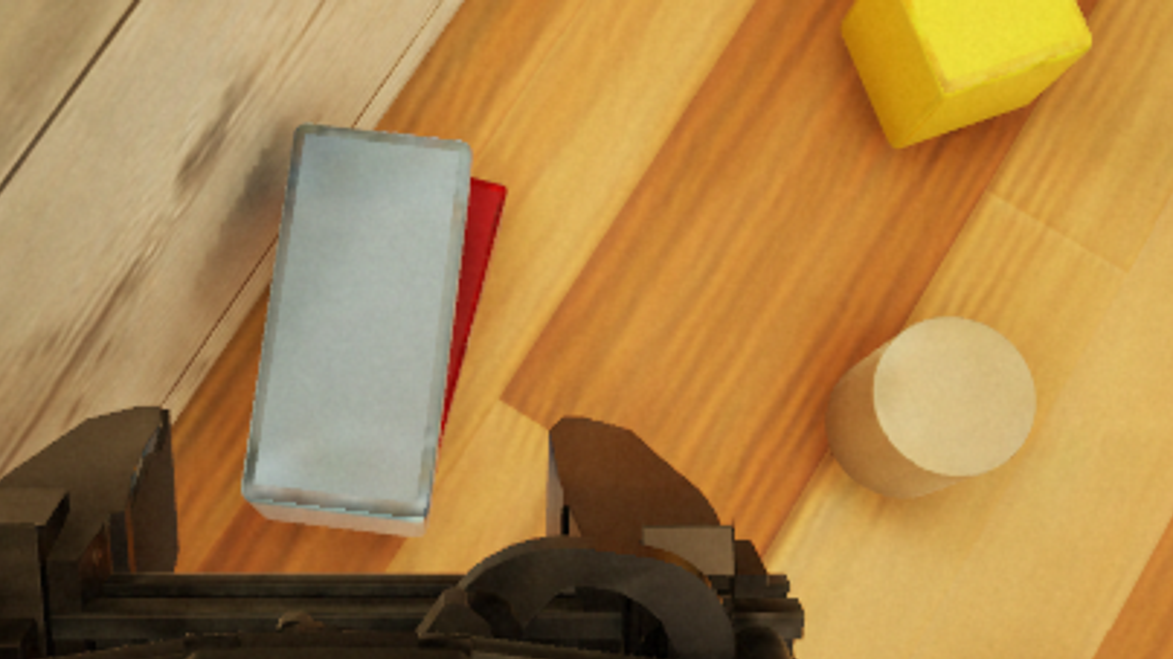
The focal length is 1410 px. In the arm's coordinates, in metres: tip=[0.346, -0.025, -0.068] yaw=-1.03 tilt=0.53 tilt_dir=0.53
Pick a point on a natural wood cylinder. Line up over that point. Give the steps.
Natural wood cylinder: at (918, 387)
Where the gripper would land: (365, 484)
Offset right in the image ≈ 0.093 m
Offset up in the image ≈ 0.020 m
Image right, in the arm's axes = (cos(yaw), sin(yaw)) = (cos(-1.03), sin(-1.03)) = (0.515, -0.857)
Image up, in the arm's axes = (-sin(yaw), cos(yaw)) = (0.857, 0.515)
Move = offset right * image right + offset up * image up = 0.093 * (0.515, -0.857) + 0.020 * (0.857, 0.515) = (0.065, -0.069) m
New position = tip + move = (0.346, -0.025) + (0.065, -0.069) = (0.411, -0.094) m
Distance to move = sqrt(0.065^2 + (-0.069)^2) = 0.095 m
Lined up before the move (within 0.02 m)? 0.095 >= 0.02, so no
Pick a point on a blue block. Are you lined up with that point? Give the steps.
Blue block: at (373, 373)
Where the gripper would land: (365, 484)
Offset right in the image ≈ 0.001 m
Offset up in the image ≈ 0.017 m
Image right, in the arm's axes = (cos(yaw), sin(yaw)) = (cos(-1.03), sin(-1.03)) = (0.515, -0.857)
Image up, in the arm's axes = (-sin(yaw), cos(yaw)) = (0.857, 0.515)
Move = offset right * image right + offset up * image up = 0.001 * (0.515, -0.857) + 0.017 * (0.857, 0.515) = (0.015, 0.008) m
New position = tip + move = (0.346, -0.025) + (0.015, 0.008) = (0.361, -0.017) m
Distance to move = sqrt(0.015^2 + 0.008^2) = 0.017 m
Lined up (within 0.02 m)? 0.017 < 0.02, so yes
